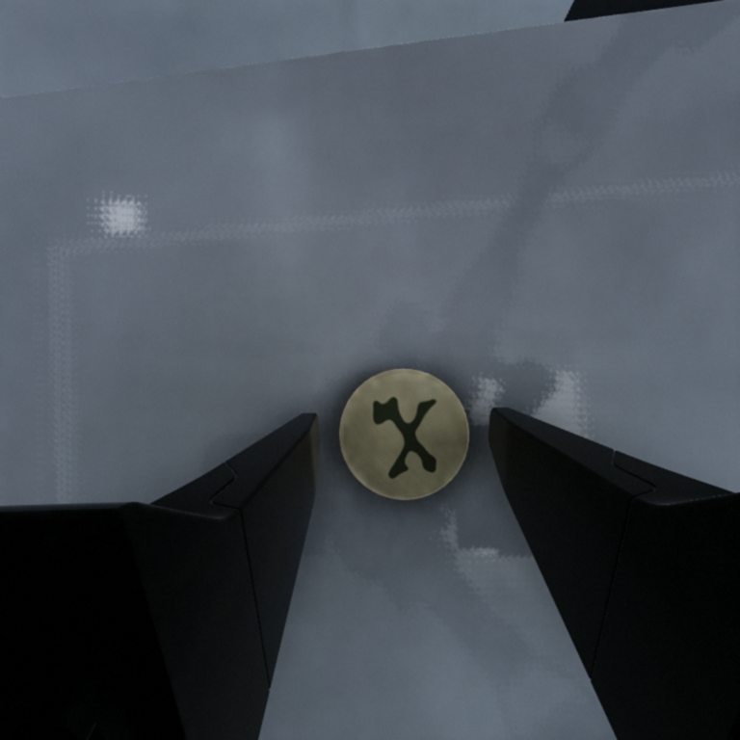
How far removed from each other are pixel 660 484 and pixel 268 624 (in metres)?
0.07

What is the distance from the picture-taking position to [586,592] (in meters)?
0.07

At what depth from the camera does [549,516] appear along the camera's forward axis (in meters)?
0.08

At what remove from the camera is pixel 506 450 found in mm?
97

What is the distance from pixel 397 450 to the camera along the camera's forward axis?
112mm

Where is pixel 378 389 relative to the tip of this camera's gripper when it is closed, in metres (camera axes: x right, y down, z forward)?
(-0.007, -0.010, 0.003)

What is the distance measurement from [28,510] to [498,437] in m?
0.09

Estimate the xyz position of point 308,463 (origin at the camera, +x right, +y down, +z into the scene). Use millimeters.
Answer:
(-14, 21, 93)

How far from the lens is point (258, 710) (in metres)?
0.07

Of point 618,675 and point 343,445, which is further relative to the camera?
point 343,445

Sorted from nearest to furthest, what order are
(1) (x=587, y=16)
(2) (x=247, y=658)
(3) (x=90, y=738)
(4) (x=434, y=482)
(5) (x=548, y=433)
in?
1. (3) (x=90, y=738)
2. (2) (x=247, y=658)
3. (5) (x=548, y=433)
4. (4) (x=434, y=482)
5. (1) (x=587, y=16)

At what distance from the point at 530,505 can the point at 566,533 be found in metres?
0.01

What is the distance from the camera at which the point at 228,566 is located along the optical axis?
55mm

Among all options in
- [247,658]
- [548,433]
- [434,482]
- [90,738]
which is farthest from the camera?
[434,482]

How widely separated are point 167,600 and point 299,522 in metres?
0.05

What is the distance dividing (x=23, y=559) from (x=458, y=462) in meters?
0.09

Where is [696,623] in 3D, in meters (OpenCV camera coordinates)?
(0.039, 0.030, 0.049)

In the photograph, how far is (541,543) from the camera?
84 millimetres

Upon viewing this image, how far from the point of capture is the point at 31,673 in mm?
37

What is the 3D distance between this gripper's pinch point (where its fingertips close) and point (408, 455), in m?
0.007

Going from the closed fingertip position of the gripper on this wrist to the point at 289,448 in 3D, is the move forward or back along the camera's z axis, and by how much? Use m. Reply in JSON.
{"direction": "back", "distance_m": 0.030}

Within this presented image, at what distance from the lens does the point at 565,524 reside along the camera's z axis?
0.245 feet

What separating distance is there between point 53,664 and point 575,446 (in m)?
0.08

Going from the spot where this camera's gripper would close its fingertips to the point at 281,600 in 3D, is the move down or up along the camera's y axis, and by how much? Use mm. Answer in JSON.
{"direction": "down", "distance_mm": 26}

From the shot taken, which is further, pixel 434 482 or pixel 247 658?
pixel 434 482

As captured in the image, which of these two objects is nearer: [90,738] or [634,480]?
[90,738]

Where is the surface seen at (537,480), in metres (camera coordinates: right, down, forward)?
(0.034, 0.022, 0.083)
